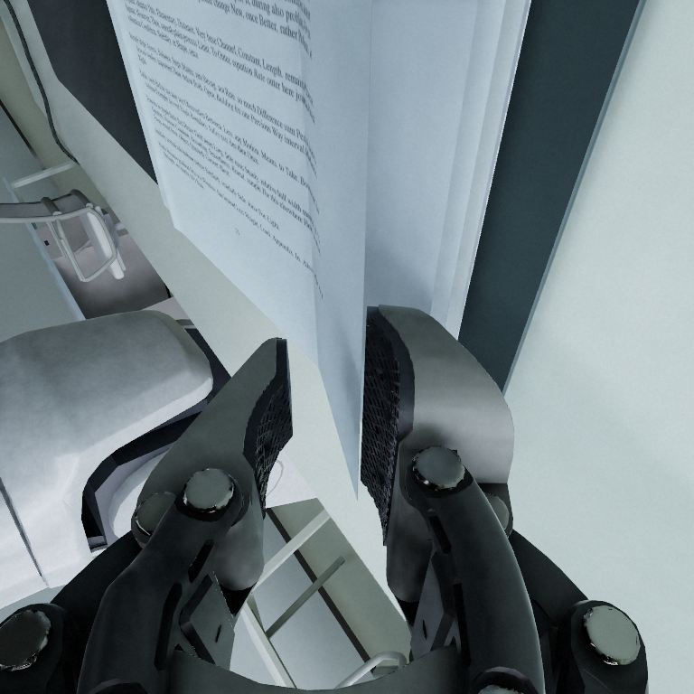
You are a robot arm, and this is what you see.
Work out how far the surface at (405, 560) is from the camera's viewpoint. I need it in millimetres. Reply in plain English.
Approximately 94 mm.

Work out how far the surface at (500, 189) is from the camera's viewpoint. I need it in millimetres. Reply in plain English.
Approximately 99 mm.

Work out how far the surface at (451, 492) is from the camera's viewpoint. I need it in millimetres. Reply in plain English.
Approximately 78 mm.

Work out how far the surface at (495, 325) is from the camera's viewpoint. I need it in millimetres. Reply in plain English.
Approximately 117 mm.

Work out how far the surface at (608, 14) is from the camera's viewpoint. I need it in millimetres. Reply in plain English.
Approximately 71 mm.

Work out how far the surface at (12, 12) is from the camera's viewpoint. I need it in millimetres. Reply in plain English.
Approximately 491 mm.

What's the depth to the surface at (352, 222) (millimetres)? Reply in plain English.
Its depth is about 99 mm.

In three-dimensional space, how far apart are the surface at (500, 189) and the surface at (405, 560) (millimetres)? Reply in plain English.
That's roughly 72 mm.

